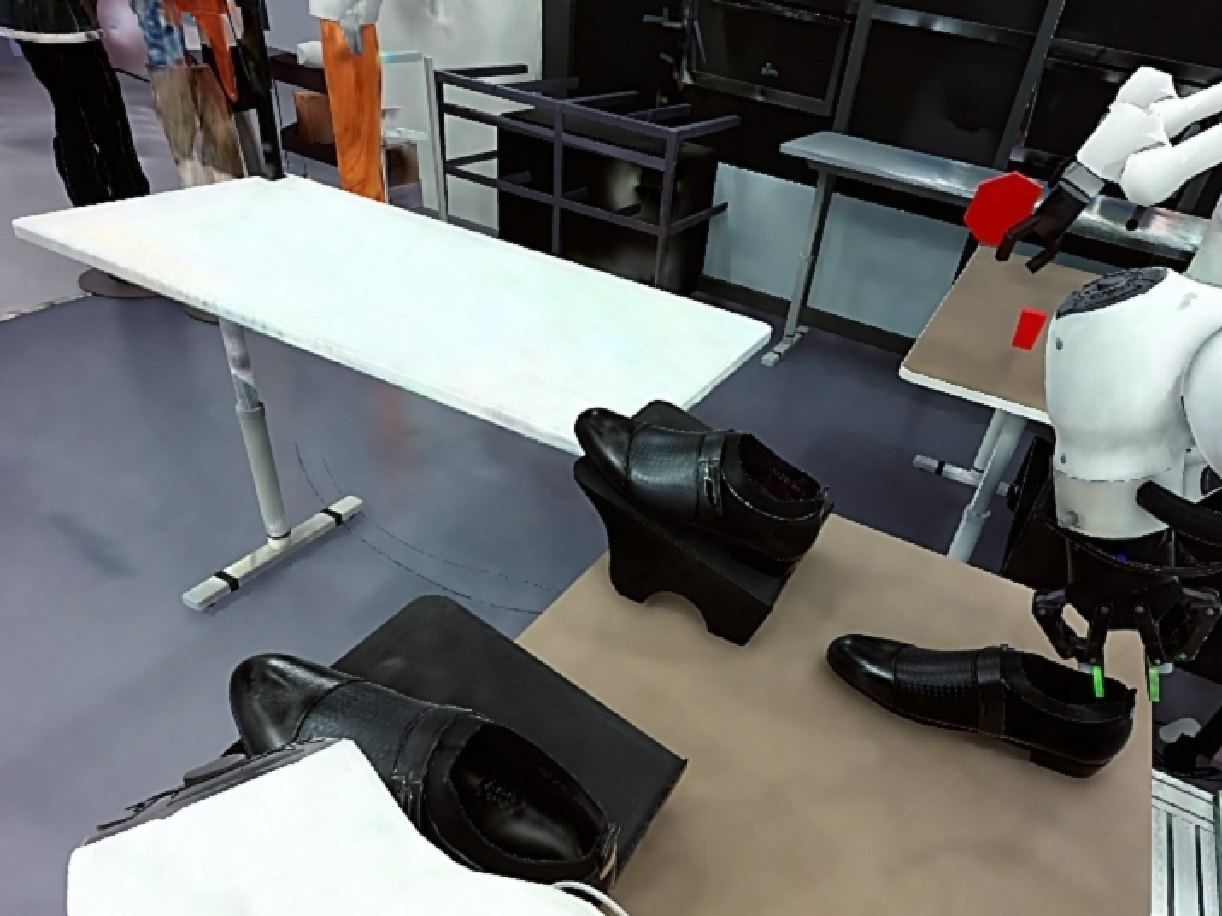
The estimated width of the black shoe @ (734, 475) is 0.106m.
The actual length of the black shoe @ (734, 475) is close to 0.273m.
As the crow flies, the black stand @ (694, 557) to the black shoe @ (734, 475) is 0.092m.
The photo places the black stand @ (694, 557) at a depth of 0.787m.
